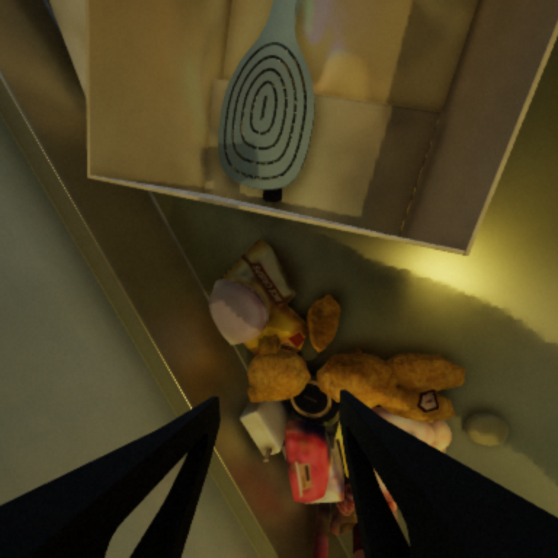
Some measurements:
Query: Would the gripper still be short of the point at (281, 272) after advancing 8 cm in the direction it points?
Result: Yes
Query: how far is the golden-brown plush toy near (398, 391) in front of gripper along the direction its pointing
Result: 12.9 cm
Query: Which horizontal and vertical shift centers the end effector on the white charger block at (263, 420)?
Result: Left by 2.8 cm; down by 12.5 cm
Query: how much do we shift the wrist sideways to center the fingers on the blue hairbrush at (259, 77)
Result: Left by 2.3 cm
